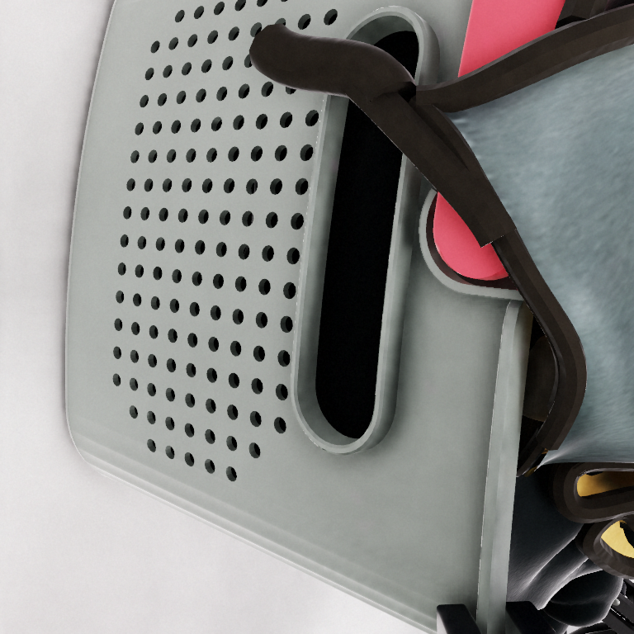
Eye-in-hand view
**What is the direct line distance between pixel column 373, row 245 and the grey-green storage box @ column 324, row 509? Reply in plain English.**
It's about 7.8 centimetres.

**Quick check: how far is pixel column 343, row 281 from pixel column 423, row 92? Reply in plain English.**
Around 6.8 centimetres, point to point.

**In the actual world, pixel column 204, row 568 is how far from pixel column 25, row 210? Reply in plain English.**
roughly 20.9 centimetres

